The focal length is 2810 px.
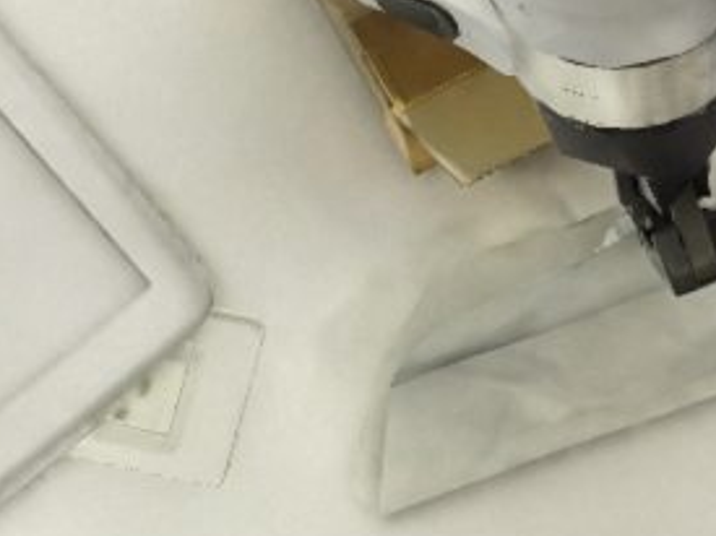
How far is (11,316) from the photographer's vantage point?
1163 millimetres

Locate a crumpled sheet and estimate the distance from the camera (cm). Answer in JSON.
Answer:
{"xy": [469, 386], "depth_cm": 111.3}

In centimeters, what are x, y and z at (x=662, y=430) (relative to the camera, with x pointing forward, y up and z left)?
(111.7, -6.5, -12.1)

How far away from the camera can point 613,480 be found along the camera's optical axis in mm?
1112

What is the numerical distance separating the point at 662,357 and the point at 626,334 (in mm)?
18

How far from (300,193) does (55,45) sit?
0.131 metres

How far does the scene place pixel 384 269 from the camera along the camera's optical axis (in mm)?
1157

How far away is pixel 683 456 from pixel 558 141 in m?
0.215

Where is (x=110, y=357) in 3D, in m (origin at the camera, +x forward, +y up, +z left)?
(1.145, -0.037, 0.101)

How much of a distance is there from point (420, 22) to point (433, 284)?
0.261 meters

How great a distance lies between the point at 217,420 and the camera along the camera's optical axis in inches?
44.90

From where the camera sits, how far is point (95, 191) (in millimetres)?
1173

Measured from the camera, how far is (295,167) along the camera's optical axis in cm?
117.8

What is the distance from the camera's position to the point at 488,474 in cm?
111.6

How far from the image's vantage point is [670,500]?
3.629 ft
